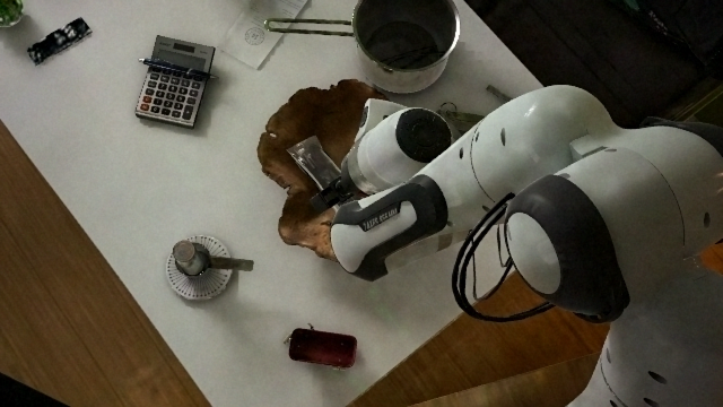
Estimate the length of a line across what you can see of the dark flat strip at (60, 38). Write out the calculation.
Real size ≈ 10.9 cm
Edges: (30, 57), (86, 24)
Size in the image = √((86 - 30)² + (57 - 24)²) = 65 px
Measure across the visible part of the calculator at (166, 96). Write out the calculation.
Real size ≈ 10.2 cm
Edges: (141, 91), (200, 104)
Size in the image = √((200 - 141)² + (104 - 91)²) = 60 px
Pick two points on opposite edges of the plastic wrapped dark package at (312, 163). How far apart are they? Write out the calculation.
Real size ≈ 4.7 cm
Edges: (302, 171), (326, 153)
Size in the image = √((326 - 302)² + (171 - 153)²) = 30 px
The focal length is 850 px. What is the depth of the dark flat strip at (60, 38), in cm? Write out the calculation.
Distance = focal length · real size / size in the image = 850 · 10.9 / 65 = 142.5 cm
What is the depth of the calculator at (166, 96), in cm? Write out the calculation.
Distance = focal length · real size / size in the image = 850 · 10.2 / 60 = 144.5 cm
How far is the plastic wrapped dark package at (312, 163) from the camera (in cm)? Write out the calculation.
Distance = focal length · real size / size in the image = 850 · 4.7 / 30 = 133.2 cm
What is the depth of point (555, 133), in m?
0.71
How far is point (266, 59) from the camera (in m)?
1.45
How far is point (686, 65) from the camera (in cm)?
171.1
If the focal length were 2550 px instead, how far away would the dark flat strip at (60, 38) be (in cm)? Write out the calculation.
Distance = focal length · real size / size in the image = 2550 · 10.9 / 65 = 427.6 cm
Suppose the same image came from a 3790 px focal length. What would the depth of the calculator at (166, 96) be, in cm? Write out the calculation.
Distance = focal length · real size / size in the image = 3790 · 10.2 / 60 = 644.3 cm
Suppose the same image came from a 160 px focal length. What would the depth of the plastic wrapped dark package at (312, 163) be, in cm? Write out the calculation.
Distance = focal length · real size / size in the image = 160 · 4.7 / 30 = 25.1 cm
